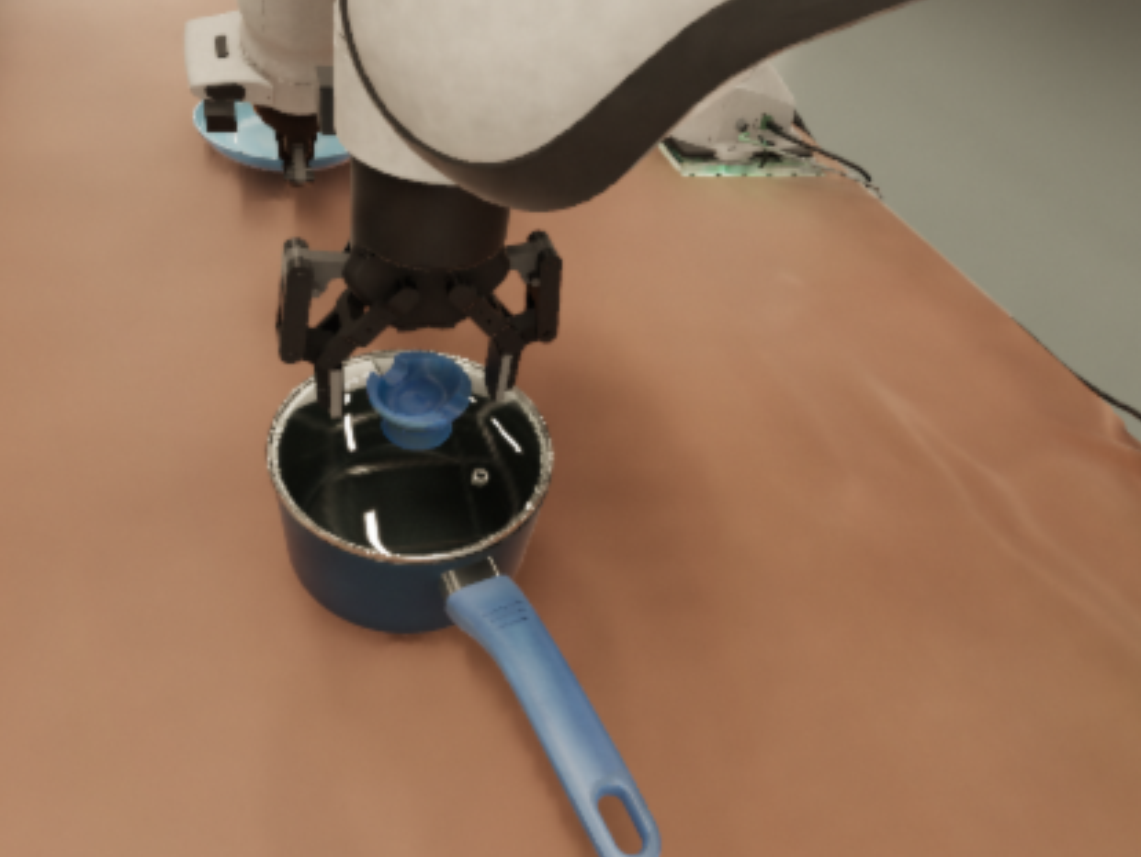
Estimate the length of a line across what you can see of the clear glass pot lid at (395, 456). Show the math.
Physical size ≈ 17.2 cm
Opposite edges: (265, 456), (553, 456)
Size in the image = 553 - 265 = 288 px
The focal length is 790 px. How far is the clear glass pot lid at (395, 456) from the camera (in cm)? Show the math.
Distance from the camera = focal length × physical size / size in the image = 790 × 17.2 / 288 = 47.2 cm
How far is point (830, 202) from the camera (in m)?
1.042
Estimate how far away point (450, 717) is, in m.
0.456
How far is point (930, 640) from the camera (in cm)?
55.0
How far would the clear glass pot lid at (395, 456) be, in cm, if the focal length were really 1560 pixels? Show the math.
Distance from the camera = focal length × physical size / size in the image = 1560 × 17.2 / 288 = 93.2 cm
